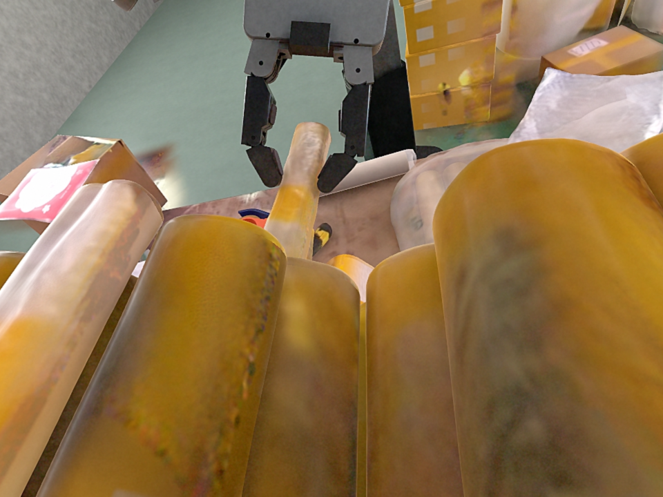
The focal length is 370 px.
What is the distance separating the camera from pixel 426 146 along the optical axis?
5.162 ft

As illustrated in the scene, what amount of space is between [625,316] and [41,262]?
242 millimetres

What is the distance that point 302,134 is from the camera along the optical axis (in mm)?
490

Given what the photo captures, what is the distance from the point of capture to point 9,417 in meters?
0.13

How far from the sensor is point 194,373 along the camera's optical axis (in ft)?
0.54

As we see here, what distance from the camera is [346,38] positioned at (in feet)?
1.30

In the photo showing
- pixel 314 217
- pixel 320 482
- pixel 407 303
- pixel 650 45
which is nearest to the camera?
pixel 320 482

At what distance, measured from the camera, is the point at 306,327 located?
22.9 cm

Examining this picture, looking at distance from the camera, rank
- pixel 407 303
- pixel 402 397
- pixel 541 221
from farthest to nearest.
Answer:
pixel 407 303, pixel 402 397, pixel 541 221

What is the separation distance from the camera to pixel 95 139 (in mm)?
944

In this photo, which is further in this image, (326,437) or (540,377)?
(326,437)

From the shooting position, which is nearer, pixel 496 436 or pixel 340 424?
pixel 496 436

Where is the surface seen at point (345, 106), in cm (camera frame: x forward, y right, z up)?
(41.2, 1.3, 15.8)

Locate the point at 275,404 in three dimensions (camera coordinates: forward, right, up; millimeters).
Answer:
(198, -32, -85)

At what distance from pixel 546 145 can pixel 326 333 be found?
151 mm

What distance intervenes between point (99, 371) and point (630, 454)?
0.654 ft

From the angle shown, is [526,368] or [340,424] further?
[340,424]

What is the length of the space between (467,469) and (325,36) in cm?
38.2

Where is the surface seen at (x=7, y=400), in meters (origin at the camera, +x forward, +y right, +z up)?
(0.131, -0.127, -0.059)

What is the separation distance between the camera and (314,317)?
0.23 m

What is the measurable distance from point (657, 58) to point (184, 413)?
7.056 ft

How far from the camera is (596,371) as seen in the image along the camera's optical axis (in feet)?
0.38

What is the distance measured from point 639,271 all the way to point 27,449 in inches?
9.16
